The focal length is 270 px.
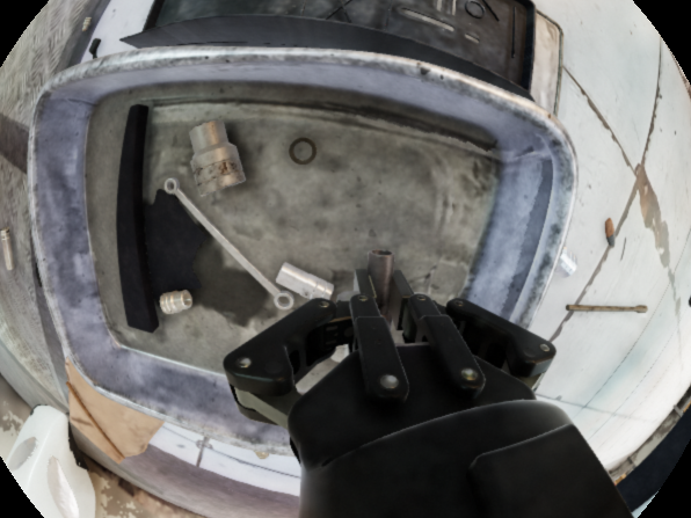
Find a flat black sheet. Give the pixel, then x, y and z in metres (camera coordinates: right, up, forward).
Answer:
(175, 270), at (-0.136, -0.009, 0.187)

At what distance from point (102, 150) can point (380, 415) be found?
26.7 centimetres

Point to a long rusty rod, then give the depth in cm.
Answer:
[637, 309], 22.7 cm

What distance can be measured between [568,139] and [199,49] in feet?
0.635

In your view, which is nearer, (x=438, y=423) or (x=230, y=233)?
(x=438, y=423)

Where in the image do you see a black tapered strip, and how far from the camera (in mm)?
(133, 137), 137 mm

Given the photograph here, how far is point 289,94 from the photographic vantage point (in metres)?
0.150

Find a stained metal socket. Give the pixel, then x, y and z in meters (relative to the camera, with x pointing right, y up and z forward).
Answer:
(216, 163), at (-0.074, 0.055, 0.137)

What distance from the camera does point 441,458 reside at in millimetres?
32

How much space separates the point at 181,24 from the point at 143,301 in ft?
0.683

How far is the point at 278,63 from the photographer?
96 millimetres

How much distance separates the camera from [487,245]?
18.3 cm

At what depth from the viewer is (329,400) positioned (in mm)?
70

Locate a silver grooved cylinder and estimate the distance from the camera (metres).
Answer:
(288, 279), 0.178 metres

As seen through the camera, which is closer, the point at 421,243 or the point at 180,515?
the point at 421,243

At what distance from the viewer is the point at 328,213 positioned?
17.9 centimetres

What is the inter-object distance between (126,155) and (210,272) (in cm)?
11.4

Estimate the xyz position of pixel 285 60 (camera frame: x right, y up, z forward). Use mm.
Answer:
(-25, 86, 93)

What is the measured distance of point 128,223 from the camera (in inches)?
6.25

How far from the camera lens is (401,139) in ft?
0.535

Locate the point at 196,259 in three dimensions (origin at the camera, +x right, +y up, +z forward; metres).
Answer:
(-0.115, 0.000, 0.187)

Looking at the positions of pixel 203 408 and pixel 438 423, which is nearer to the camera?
pixel 438 423
